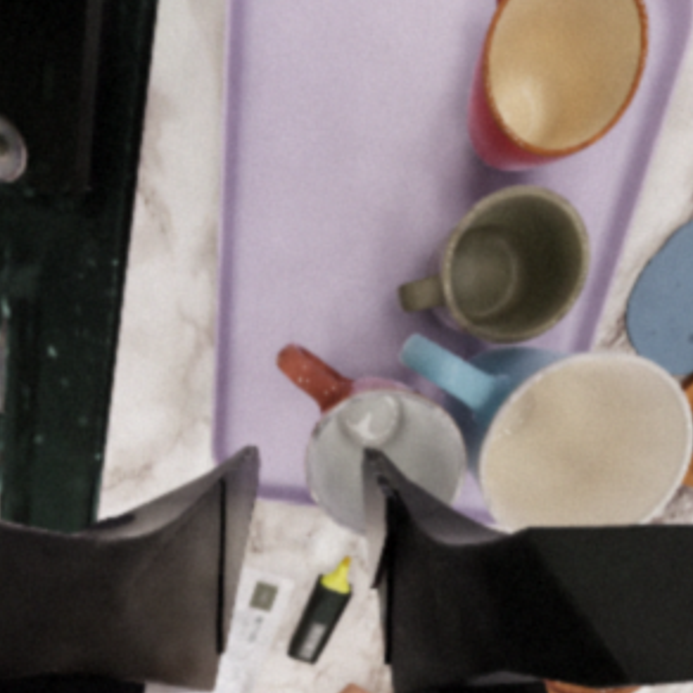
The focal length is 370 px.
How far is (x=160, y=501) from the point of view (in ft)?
0.261

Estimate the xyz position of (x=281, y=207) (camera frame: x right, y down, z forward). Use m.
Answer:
(-0.037, -0.068, 0.231)

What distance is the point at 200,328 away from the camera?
0.236m

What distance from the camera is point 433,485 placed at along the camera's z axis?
0.168m

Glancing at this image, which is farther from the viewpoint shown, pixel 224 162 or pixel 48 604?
pixel 224 162

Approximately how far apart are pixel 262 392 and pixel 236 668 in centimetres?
22.8

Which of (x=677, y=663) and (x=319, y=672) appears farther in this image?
(x=319, y=672)

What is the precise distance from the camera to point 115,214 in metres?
0.231

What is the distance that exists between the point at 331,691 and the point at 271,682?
5.1 cm

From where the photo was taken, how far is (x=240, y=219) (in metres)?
0.230

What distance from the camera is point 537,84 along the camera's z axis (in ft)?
0.728

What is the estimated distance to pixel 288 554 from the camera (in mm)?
247

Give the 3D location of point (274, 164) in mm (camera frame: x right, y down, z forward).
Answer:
(-39, -88, 229)

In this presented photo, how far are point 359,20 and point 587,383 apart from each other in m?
0.211

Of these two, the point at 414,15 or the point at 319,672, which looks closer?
the point at 414,15

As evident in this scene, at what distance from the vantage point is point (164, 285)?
23.4 cm

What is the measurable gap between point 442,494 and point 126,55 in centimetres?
26.7
